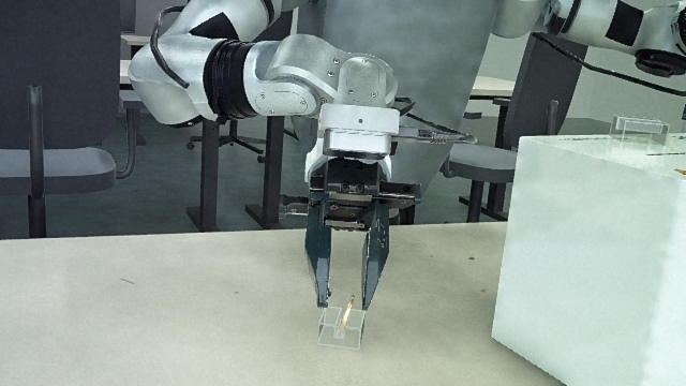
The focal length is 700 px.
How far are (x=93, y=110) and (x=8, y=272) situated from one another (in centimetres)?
160.9

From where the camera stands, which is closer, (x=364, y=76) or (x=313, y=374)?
(x=313, y=374)

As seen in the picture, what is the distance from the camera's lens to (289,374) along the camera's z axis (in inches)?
16.29

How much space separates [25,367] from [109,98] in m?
1.757

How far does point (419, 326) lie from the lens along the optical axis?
494 mm

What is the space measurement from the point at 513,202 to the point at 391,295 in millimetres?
137

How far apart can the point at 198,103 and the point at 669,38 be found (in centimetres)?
52.7

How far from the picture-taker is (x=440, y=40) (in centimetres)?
74.4

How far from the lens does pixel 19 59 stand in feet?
6.242

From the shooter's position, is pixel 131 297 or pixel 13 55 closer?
pixel 131 297

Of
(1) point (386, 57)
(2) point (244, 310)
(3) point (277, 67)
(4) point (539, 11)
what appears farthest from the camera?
(4) point (539, 11)

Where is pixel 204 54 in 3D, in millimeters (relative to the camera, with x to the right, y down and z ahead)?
(-113, -113, 564)

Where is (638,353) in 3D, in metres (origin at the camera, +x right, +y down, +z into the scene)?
(0.161, 0.087, 0.379)

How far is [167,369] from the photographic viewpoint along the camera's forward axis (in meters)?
0.409

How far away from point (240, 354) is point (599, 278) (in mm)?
220

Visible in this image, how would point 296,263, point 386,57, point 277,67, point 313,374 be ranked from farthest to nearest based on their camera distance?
point 386,57 > point 296,263 > point 277,67 > point 313,374

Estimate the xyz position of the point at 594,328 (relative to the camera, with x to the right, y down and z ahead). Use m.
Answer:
(0.146, 0.079, 0.404)

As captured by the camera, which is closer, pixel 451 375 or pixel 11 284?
pixel 451 375

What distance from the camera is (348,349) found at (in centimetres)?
45.2

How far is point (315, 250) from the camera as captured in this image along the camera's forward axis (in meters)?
0.462

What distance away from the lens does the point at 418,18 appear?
28.61 inches

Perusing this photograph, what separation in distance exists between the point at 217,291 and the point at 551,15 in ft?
1.696

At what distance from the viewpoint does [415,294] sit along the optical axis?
1.809ft
